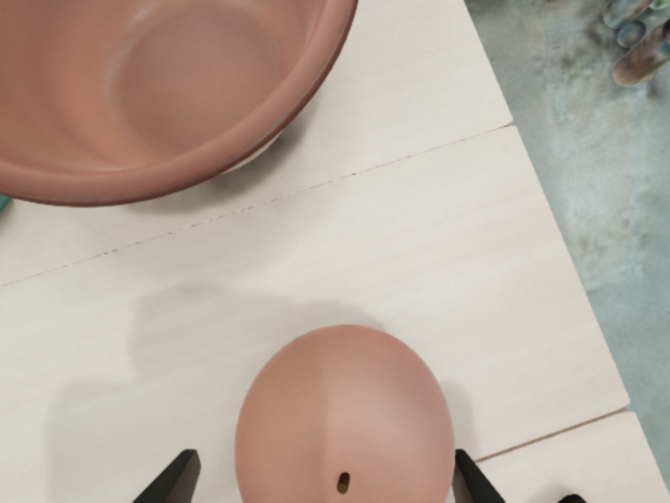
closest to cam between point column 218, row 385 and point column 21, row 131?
point column 21, row 131

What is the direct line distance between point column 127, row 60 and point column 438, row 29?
16.2cm

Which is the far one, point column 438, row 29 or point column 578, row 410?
point column 438, row 29

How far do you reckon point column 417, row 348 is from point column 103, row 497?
16.0cm

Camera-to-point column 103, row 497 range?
13.8cm

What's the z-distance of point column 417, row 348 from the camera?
13.8cm

